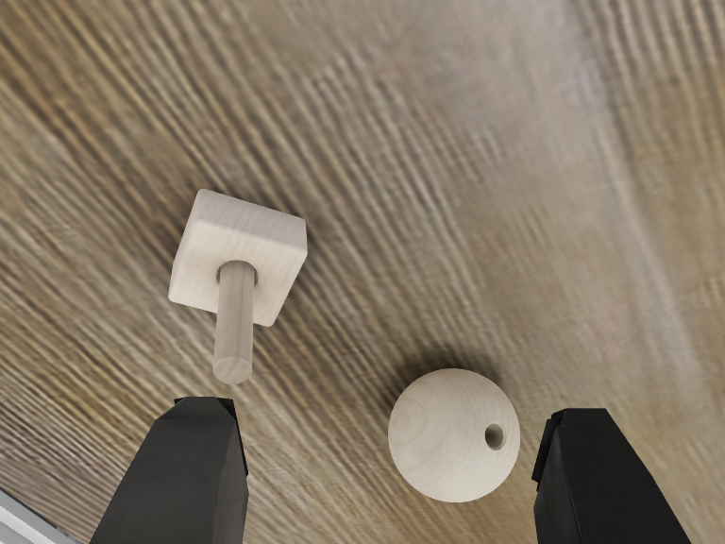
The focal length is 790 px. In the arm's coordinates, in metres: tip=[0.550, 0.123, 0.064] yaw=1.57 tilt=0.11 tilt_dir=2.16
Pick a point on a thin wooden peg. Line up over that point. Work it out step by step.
Thin wooden peg: at (231, 364)
Going straight down, the gripper lands at: (348, 152)
Error right in the image ~ -0.030 m
Error up in the image ~ -0.025 m
Image right, in the arm's axes = (cos(yaw), sin(yaw)) = (cos(1.57), sin(1.57)) = (0.001, 1.000)
Image up, in the arm's axes = (-sin(yaw), cos(yaw)) = (-1.000, 0.001)
Move = error right * image right + error up * image up = -0.030 * (0.001, 1.000) + (-0.025) * (-1.000, 0.001) = (0.025, -0.030) m
New position = tip + move = (0.550, 0.123) + (0.025, -0.030) = (0.575, 0.093) m
Distance to move = sqrt(0.025**2 + (-0.030)**2) = 0.039 m
Lined up already (within 0.02 m)? 0.039 >= 0.02, so no
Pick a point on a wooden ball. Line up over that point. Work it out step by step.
Wooden ball: at (447, 427)
Going straight down, the gripper lands at: (348, 152)
Error right in the image ~ 0.026 m
Error up in the image ~ -0.074 m
Image right, in the arm's axes = (cos(yaw), sin(yaw)) = (cos(1.57), sin(1.57)) = (0.001, 1.000)
Image up, in the arm's axes = (-sin(yaw), cos(yaw)) = (-1.000, 0.001)
Move = error right * image right + error up * image up = 0.026 * (0.001, 1.000) + (-0.074) * (-1.000, 0.001) = (0.074, 0.026) m
New position = tip + move = (0.550, 0.123) + (0.074, 0.026) = (0.624, 0.149) m
Distance to move = sqrt(0.074**2 + 0.026**2) = 0.078 m
Lined up already (within 0.02 m)? 0.078 >= 0.02, so no
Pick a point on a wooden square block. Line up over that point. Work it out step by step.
Wooden square block: at (278, 266)
Going straight down, the gripper lands at: (348, 152)
Error right in the image ~ -0.019 m
Error up in the image ~ -0.024 m
Image right, in the arm's axes = (cos(yaw), sin(yaw)) = (cos(1.57), sin(1.57)) = (0.001, 1.000)
Image up, in the arm's axes = (-sin(yaw), cos(yaw)) = (-1.000, 0.001)
Move = error right * image right + error up * image up = -0.019 * (0.001, 1.000) + (-0.024) * (-1.000, 0.001) = (0.024, -0.019) m
New position = tip + move = (0.550, 0.123) + (0.024, -0.019) = (0.574, 0.104) m
Distance to move = sqrt(0.024**2 + (-0.019)**2) = 0.031 m
Lined up already (within 0.02 m)? 0.031 >= 0.02, so no
